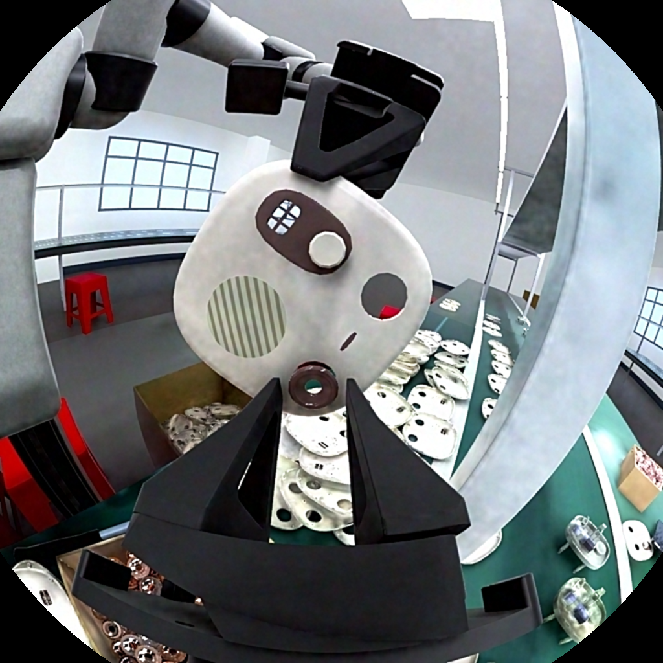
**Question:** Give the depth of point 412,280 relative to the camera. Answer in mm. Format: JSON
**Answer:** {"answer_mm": 108}

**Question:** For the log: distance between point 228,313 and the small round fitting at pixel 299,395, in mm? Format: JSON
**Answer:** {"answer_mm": 46}

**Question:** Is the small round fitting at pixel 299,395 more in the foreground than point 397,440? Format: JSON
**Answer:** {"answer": false}

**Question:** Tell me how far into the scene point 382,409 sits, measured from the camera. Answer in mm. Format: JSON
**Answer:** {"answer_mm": 496}

